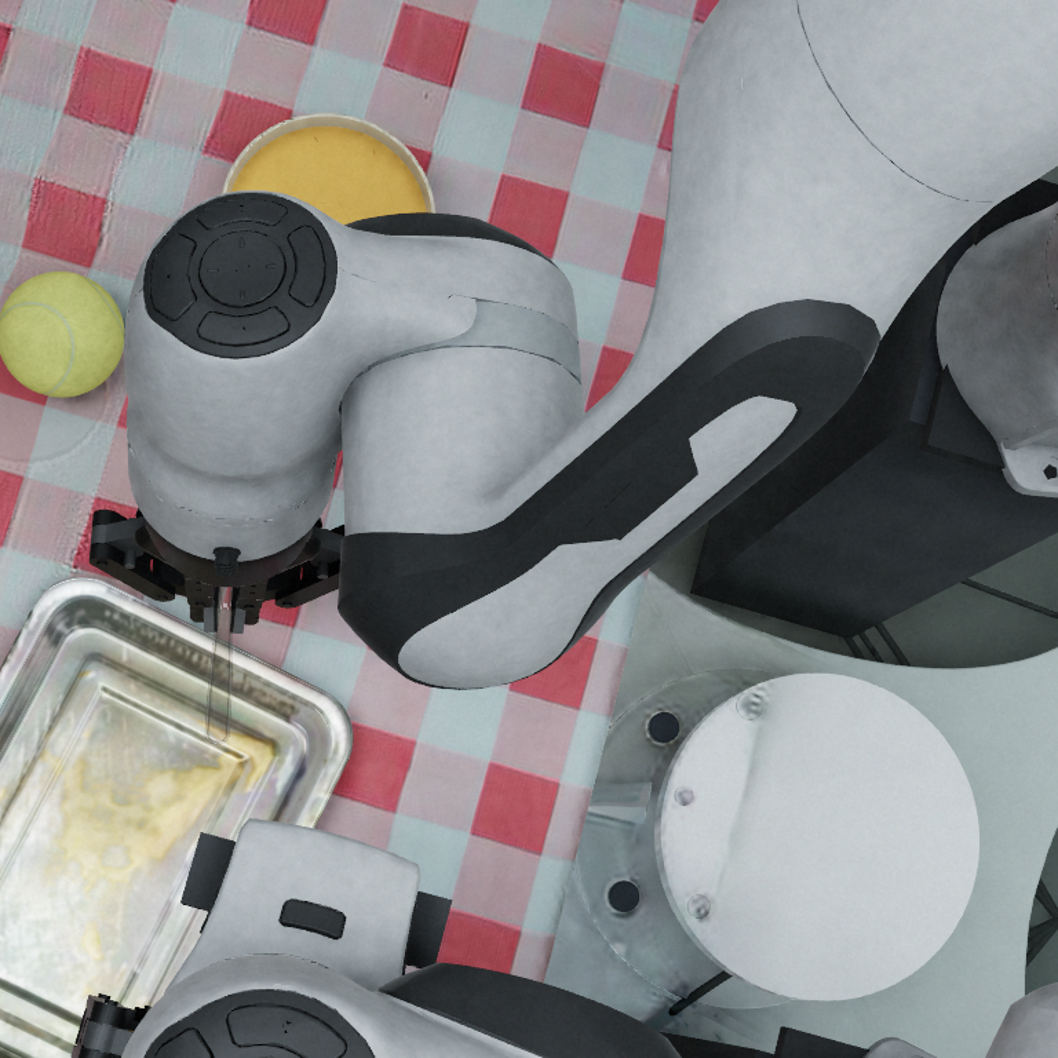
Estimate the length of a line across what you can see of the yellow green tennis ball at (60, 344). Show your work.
Real size ≈ 6.5 cm
Endpoints: (60, 271), (60, 396)
Size in pixels = 396 - 271 = 125 px
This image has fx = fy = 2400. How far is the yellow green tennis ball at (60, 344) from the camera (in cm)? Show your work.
Depth = focal length × real size / size in pixels = 2400 × 6.5 / 125 = 124.8 cm
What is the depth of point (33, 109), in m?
1.328
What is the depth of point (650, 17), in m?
1.379
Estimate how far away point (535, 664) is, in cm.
90.8
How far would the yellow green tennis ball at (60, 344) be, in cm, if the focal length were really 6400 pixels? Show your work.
Depth = focal length × real size / size in pixels = 6400 × 6.5 / 125 = 332.8 cm
